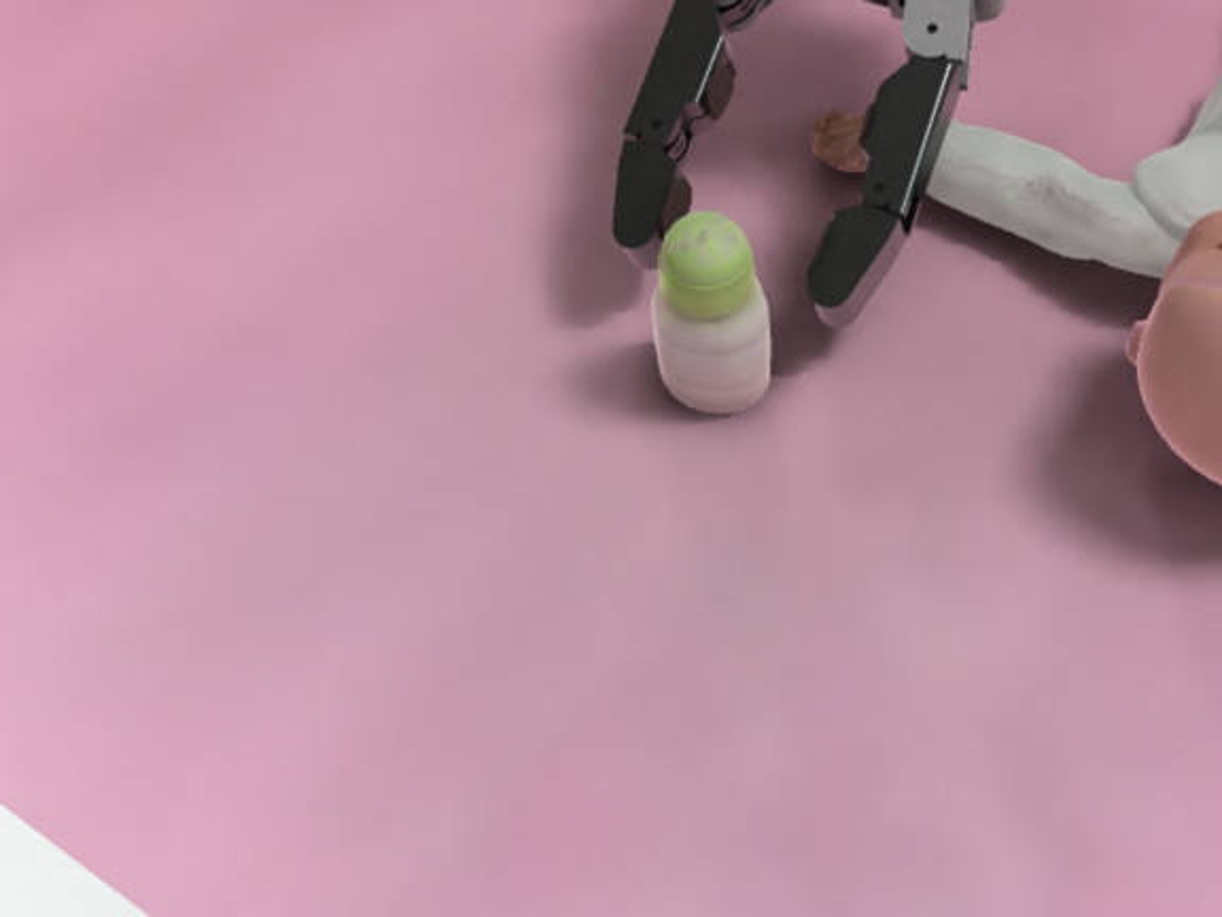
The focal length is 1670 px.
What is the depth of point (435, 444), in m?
0.78
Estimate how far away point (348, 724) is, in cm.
68.9
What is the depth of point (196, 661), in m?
0.71
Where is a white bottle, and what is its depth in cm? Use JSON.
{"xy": [690, 353], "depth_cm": 75.1}
